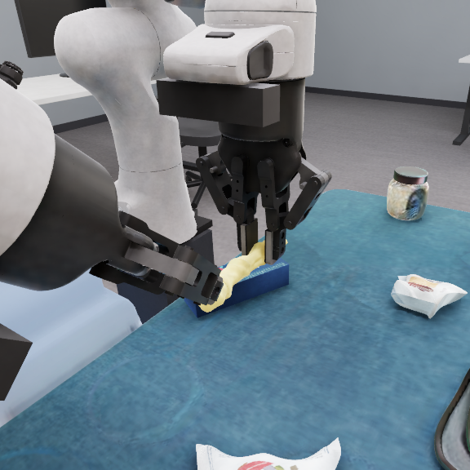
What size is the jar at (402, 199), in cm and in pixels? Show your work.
Physical span ≈ 8.1 cm
Edge pixels: (386, 198), (427, 202)
Apparent span = √((427 − 386)² + (202 − 198)²) = 41 px
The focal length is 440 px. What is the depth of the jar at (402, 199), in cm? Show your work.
Depth = focal length × physical span / apparent span = 440 × 8.1 / 41 = 86.9 cm
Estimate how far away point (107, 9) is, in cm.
63.6
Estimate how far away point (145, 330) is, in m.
0.612
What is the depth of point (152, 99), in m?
0.697
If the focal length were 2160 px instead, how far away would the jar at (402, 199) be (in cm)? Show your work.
Depth = focal length × physical span / apparent span = 2160 × 8.1 / 41 = 426.7 cm
